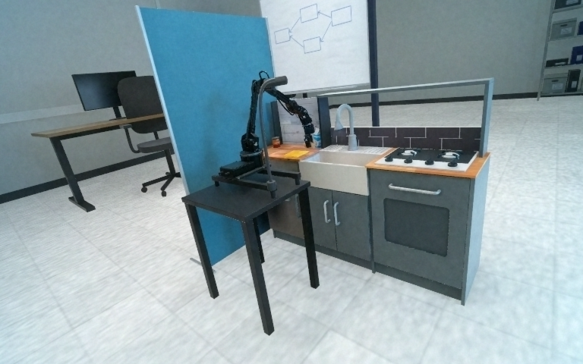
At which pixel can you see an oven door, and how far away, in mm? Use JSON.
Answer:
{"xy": [427, 211], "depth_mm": 1070}

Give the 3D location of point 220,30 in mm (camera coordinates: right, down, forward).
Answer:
(-354, -756, 1431)

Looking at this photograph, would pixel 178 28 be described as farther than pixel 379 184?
Yes

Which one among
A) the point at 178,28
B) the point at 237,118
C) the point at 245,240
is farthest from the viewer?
the point at 237,118

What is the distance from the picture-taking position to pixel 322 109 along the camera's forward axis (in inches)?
58.08

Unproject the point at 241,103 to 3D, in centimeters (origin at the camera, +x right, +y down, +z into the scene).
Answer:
(-27.5, -43.4, 158.4)

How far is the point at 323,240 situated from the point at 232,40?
1.138 metres

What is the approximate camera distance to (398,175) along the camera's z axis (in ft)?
3.572

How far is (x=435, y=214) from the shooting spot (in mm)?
1053

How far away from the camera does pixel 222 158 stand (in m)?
1.535

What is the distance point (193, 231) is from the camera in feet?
3.965

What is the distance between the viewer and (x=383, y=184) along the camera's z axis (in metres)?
1.143

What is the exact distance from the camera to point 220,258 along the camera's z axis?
1.606m

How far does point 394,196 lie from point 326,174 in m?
0.314

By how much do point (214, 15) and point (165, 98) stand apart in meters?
0.497

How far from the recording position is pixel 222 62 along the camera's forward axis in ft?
4.800

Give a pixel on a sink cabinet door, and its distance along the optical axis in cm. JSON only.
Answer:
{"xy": [358, 213], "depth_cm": 126.2}

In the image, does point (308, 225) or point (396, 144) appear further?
point (396, 144)

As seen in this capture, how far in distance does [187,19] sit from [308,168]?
2.867 ft

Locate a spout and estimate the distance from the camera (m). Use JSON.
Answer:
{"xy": [337, 126], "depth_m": 1.324}
